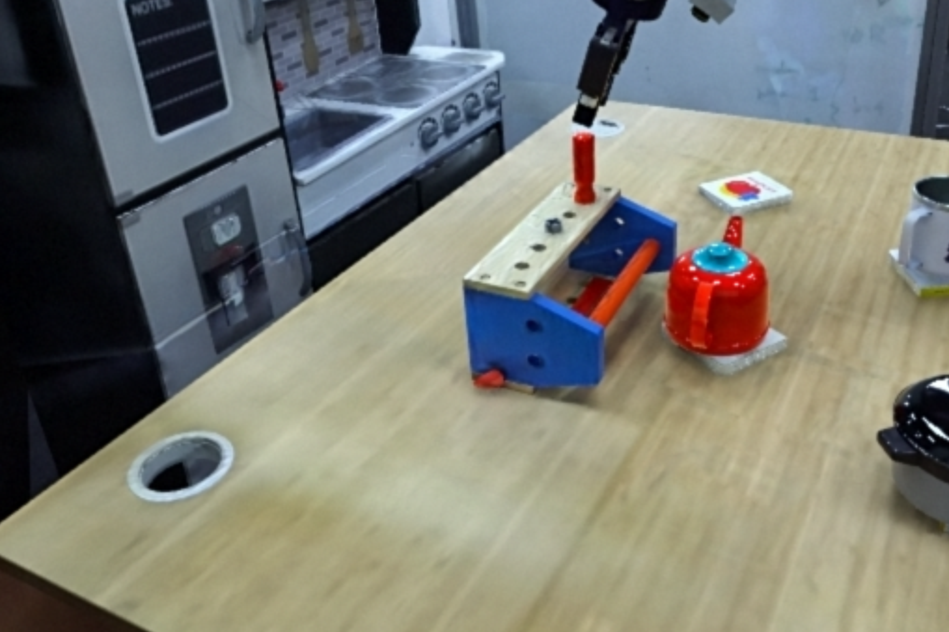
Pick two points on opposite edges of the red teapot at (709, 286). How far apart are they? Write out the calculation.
Real span: about 10.1 cm
Opposite edges: (667, 286), (769, 286)
Span in pixels = 769 - 667 = 102 px
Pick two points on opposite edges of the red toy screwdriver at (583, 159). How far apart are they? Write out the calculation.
Real span: about 8.2 cm
Opposite edges: (583, 132), (585, 204)
Span in pixels = sqrt((585 - 583)^2 + (204 - 132)^2) = 72 px
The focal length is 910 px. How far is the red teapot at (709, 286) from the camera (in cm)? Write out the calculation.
Distance = focal length * real span / span in pixels = 910 * 10.1 / 102 = 90.1 cm
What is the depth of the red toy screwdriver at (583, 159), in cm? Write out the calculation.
Distance = focal length * real span / span in pixels = 910 * 8.2 / 72 = 103.6 cm
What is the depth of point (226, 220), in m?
1.197
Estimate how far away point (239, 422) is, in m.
0.891
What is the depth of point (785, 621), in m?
0.657
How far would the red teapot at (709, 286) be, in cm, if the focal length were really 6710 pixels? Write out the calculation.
Distance = focal length * real span / span in pixels = 6710 * 10.1 / 102 = 664.4 cm
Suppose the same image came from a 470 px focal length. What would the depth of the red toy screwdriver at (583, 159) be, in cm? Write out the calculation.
Distance = focal length * real span / span in pixels = 470 * 8.2 / 72 = 53.5 cm
